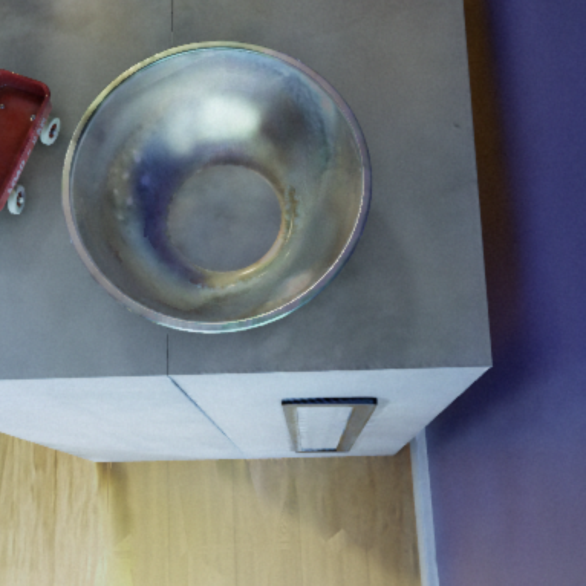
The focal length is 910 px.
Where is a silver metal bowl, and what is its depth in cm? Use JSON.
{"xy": [262, 159], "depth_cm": 65.5}
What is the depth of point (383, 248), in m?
0.641
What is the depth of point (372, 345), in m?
0.623
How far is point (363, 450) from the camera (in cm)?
126.0
